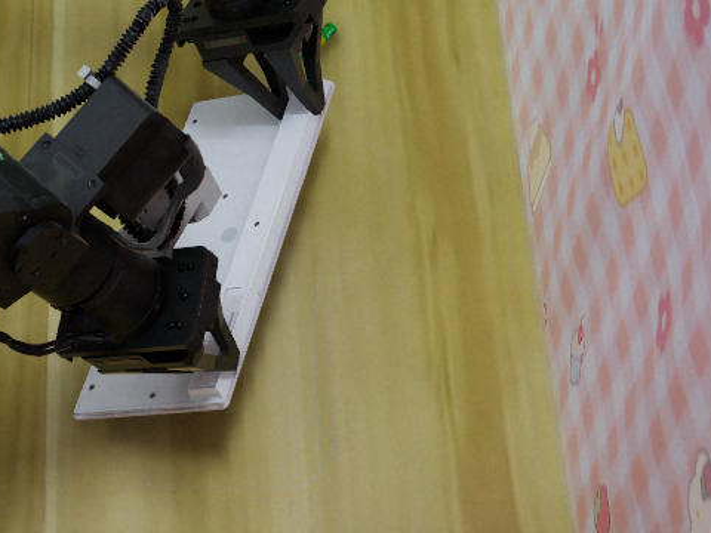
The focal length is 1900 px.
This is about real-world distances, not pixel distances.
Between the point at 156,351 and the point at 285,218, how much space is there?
18.1 centimetres

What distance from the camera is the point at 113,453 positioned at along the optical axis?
1.281m

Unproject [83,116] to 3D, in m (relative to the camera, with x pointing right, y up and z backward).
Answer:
(-0.151, 0.083, -1.054)

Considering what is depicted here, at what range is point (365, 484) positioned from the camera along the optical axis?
127.8 cm

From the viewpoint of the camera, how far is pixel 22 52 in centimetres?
147.2

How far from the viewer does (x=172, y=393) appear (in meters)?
1.233

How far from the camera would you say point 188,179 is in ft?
3.589

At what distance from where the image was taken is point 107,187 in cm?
104.6

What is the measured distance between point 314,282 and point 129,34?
0.340 m

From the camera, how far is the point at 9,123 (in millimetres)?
1058

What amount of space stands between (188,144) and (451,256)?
1.181 ft

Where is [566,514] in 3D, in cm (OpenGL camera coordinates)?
(14.2, -16.7, -127.4)

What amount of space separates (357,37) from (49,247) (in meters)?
0.543

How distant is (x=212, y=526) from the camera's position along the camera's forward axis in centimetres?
125.5

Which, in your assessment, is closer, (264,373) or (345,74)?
(264,373)

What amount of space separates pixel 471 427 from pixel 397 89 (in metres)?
0.301

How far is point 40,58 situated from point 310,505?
0.435 m

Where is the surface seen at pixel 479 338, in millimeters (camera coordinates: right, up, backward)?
(88, -51, -1348)

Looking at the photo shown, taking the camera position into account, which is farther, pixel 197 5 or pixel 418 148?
pixel 418 148

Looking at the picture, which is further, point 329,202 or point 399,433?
point 329,202

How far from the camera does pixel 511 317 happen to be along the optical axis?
1359 mm
